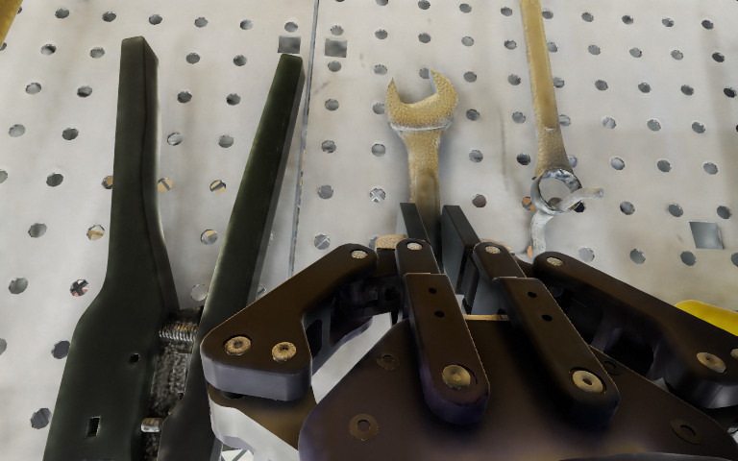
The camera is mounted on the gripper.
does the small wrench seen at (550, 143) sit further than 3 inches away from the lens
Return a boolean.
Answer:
true
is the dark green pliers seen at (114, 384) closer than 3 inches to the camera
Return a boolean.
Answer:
false
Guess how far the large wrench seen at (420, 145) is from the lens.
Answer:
approx. 7.2 inches
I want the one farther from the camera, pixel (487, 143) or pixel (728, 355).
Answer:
pixel (487, 143)
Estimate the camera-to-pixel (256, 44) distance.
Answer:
approx. 8.4 inches
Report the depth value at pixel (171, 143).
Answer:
approx. 17.3 inches
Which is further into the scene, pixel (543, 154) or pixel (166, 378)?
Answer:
pixel (543, 154)
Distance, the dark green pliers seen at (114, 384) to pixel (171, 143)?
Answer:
approx. 14.6 inches
